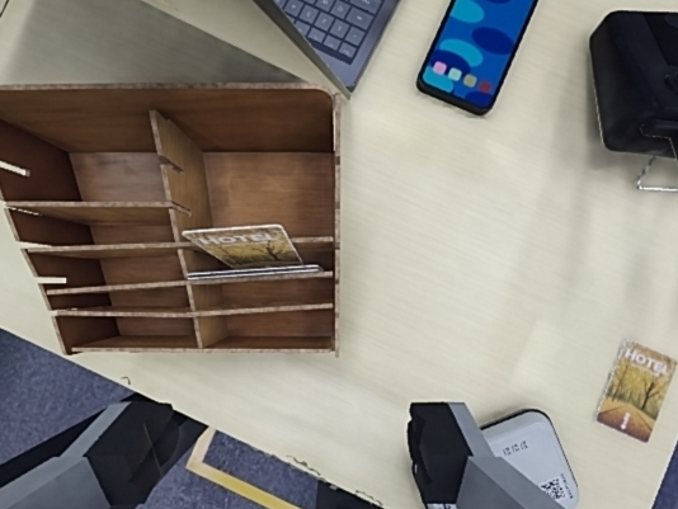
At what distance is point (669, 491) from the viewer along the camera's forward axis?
0.905 m

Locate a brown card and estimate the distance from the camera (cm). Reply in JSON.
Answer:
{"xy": [635, 368], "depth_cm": 25.2}

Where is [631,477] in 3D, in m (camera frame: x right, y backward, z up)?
(0.278, -0.242, -0.214)

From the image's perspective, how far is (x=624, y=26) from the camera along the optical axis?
0.856 ft

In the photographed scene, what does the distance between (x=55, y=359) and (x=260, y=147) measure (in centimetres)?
133.3

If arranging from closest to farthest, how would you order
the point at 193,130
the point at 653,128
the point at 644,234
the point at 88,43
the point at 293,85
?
the point at 293,85 → the point at 193,130 → the point at 653,128 → the point at 644,234 → the point at 88,43

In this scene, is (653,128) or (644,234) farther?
(644,234)

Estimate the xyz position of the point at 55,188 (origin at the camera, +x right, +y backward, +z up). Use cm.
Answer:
(-20.0, -19.1, 4.5)

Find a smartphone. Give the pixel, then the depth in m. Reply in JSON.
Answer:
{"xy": [461, 74], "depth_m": 0.278}

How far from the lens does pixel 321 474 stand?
0.242m

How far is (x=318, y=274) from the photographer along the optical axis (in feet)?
0.575

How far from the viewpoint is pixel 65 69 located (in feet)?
0.947

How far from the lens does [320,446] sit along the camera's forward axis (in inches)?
9.64

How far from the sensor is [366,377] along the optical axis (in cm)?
25.3

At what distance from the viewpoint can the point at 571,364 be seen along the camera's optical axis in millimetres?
254

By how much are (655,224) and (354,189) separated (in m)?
0.300

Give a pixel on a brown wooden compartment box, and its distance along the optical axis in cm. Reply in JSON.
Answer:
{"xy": [127, 264], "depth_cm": 22.2}

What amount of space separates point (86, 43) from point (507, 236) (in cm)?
47.3

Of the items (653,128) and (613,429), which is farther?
(613,429)

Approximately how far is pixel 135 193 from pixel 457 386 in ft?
1.066
